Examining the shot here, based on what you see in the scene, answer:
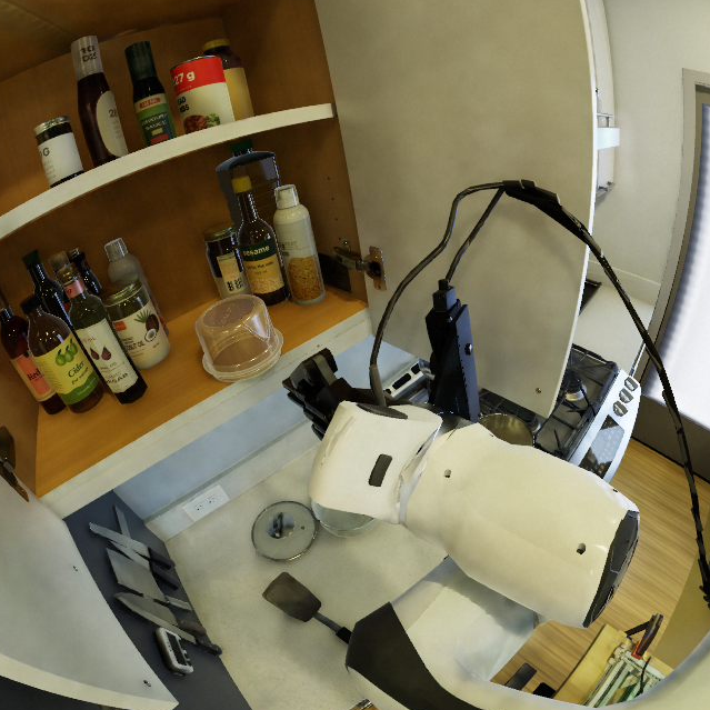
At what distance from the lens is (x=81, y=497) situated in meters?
0.356

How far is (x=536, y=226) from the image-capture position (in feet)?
0.977

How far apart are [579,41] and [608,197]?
1626 mm

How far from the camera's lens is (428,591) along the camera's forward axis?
204 mm

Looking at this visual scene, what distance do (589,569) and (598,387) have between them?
4.009 ft

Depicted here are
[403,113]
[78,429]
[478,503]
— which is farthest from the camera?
[78,429]

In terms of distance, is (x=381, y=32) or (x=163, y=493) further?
(x=163, y=493)

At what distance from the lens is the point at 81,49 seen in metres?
0.218

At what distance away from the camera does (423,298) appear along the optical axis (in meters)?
0.460

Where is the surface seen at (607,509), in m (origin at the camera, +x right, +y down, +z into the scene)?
(0.125, 0.075, 0.139)

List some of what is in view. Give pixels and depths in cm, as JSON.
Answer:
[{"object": "knife", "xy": [166, 561], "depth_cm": 68.4}, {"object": "clear plastic container", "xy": [228, 356], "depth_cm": 43.3}, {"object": "glass pot lid", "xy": [295, 525], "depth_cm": 82.5}, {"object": "oil bottle", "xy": [260, 243], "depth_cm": 53.8}]

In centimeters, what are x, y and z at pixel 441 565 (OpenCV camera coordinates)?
(6.5, 15.2, 23.0)

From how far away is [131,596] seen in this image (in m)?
0.413

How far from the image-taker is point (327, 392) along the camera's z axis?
0.307 metres

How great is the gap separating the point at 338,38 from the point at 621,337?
1.475 meters

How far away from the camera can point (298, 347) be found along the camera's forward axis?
1.646 feet

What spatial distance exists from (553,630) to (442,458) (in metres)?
1.683

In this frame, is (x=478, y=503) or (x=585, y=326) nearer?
(x=478, y=503)
